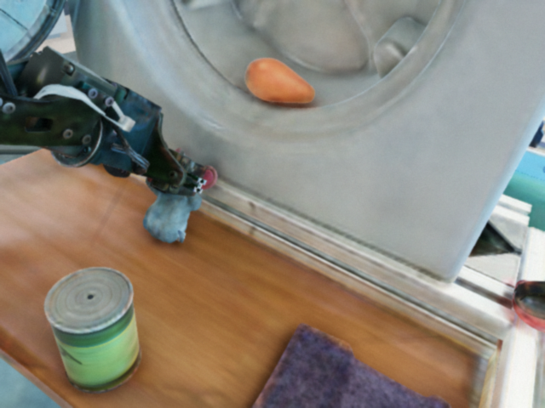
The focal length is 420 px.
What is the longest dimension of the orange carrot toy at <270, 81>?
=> ~55 millimetres
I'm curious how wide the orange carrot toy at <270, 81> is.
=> ~28 millimetres
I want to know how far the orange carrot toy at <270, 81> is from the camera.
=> ~315 millimetres
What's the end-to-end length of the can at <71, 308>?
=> ~71 millimetres
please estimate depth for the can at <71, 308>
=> ~212 millimetres
